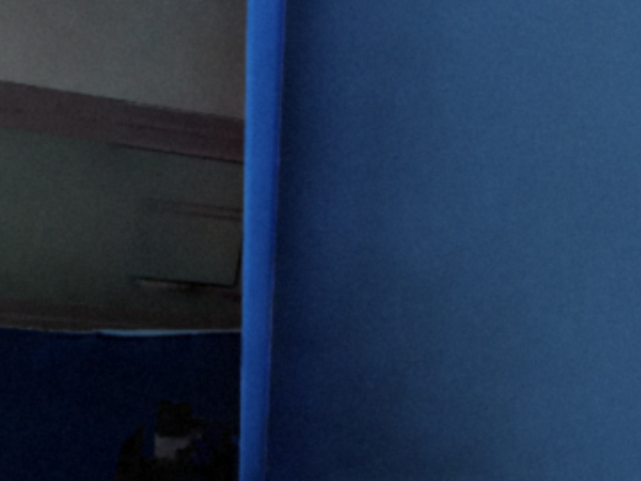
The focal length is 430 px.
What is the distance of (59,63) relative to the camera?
110.4cm

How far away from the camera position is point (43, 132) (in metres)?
1.152

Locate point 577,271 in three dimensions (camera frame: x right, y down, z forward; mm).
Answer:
(42, 7, 88)

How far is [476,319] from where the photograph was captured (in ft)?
0.290

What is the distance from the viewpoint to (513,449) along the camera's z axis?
0.098m

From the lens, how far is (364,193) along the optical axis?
0.259 ft

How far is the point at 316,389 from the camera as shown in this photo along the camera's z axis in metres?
0.089

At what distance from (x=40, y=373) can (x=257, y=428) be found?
2.991 feet

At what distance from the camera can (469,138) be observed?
79 mm

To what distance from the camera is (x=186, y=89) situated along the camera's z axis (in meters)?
1.234

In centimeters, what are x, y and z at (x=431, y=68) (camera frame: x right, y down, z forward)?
(1.4, -2.6, 7.5)

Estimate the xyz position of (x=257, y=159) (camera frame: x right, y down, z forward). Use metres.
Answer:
(-0.009, -0.009, 0.050)

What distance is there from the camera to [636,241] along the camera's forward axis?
0.088 m
